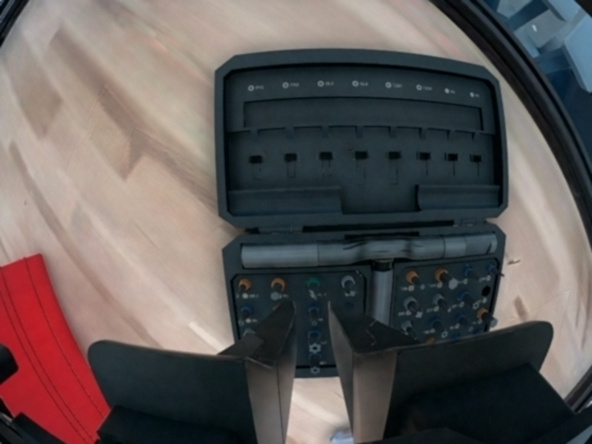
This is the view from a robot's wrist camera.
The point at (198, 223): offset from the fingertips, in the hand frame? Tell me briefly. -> 0.062 metres left, 0.030 metres up and 0.051 metres forward.
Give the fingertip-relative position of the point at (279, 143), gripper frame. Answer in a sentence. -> The move is 0.013 metres left, 0.073 metres up and 0.039 metres forward.
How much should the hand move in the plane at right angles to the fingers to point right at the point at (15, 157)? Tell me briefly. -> 0.270 metres left and 0.091 metres up.
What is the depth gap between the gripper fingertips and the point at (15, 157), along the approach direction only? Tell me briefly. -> 0.061 metres.
